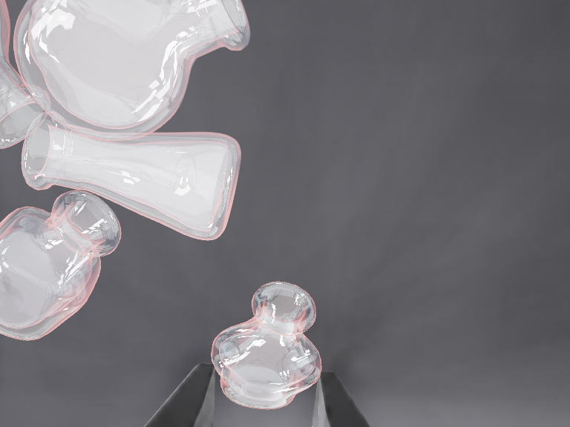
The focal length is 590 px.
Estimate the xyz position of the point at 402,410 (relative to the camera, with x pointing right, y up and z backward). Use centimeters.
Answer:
(2.4, -4.0, -12.0)

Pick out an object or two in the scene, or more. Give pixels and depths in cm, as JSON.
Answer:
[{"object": "clear bottle", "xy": [49, 273], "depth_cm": 8.1}]

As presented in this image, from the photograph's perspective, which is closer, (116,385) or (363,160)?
(363,160)

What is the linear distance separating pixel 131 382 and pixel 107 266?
3.1 centimetres

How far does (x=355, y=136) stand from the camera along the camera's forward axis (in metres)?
0.081

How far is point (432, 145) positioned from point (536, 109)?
0.014 meters

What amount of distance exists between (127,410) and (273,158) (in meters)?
0.070

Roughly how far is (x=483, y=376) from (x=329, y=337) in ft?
0.104

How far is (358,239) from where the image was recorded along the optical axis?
3.64 inches

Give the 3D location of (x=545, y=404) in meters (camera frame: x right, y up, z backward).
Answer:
(0.052, -0.038, -0.117)

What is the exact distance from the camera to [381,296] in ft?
0.328

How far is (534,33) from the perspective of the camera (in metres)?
0.072

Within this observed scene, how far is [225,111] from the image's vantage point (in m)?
0.080

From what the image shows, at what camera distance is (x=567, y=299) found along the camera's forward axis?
0.325 feet

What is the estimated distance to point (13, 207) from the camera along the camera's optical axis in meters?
0.091

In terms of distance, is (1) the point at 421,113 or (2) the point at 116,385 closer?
(1) the point at 421,113

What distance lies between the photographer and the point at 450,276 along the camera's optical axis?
0.317 feet

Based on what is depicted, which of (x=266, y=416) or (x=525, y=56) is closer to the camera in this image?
(x=525, y=56)
